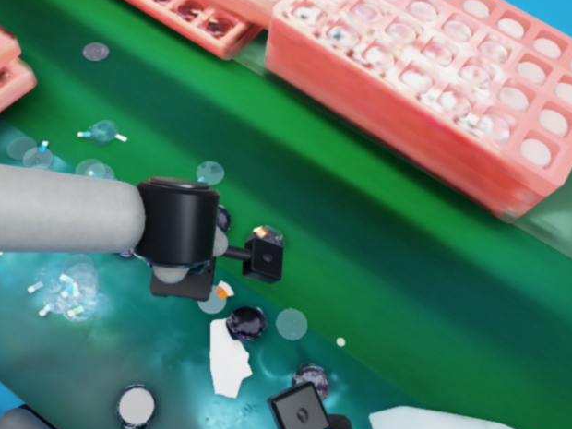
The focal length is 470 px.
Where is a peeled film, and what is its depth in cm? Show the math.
Location: (104, 132)
Edges: (88, 141), (111, 126)
Size in pixels = √((111 − 88)² + (141 − 126)²) = 27 px
True size ≈ 4.3 cm
Depth = focal length × true size / size in pixels = 470 × 4.3 / 27 = 74.9 cm
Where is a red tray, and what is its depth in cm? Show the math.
Location: (499, 214)
Edges: (263, 60), (515, 220)
Size in pixels = √((515 − 263)² + (220 − 60)²) = 299 px
True size ≈ 49.4 cm
Depth = focal length × true size / size in pixels = 470 × 49.4 / 299 = 77.7 cm
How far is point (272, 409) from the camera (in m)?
0.40
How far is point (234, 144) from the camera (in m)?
0.77
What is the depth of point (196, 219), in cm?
34.0
